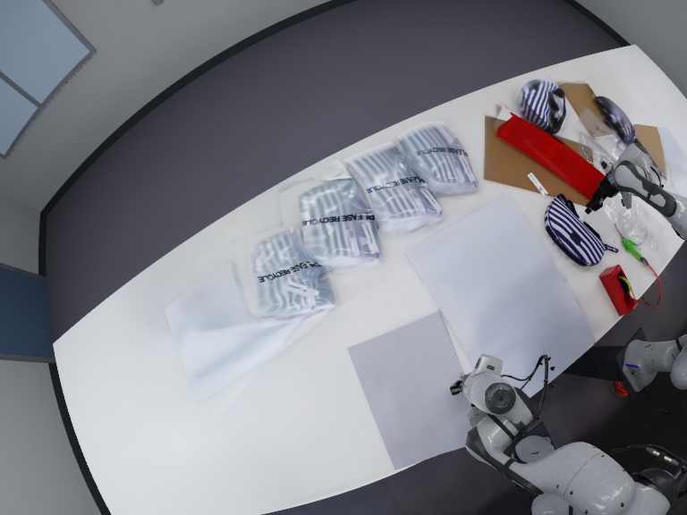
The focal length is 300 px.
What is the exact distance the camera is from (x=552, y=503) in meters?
0.43

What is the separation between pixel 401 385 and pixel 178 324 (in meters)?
0.91

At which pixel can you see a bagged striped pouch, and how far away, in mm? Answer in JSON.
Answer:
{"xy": [347, 240], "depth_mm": 1013}

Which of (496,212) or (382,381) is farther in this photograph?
(496,212)

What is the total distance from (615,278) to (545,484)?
0.86m

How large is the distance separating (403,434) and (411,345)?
315 millimetres

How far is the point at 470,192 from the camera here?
1.05m

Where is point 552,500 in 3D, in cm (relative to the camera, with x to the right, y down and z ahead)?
(51.6, 60.0, 44.3)

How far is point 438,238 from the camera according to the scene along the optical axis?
1.04 metres

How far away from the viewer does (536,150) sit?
102.6 cm

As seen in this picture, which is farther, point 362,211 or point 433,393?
point 362,211

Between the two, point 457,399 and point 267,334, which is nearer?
point 457,399

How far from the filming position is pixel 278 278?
3.261ft

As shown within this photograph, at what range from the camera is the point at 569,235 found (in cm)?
89.2

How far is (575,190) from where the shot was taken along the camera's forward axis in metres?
0.99

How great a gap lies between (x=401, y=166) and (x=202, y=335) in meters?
1.00

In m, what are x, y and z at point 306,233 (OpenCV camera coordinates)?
(-0.130, -0.083, 1.050)

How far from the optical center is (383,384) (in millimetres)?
940
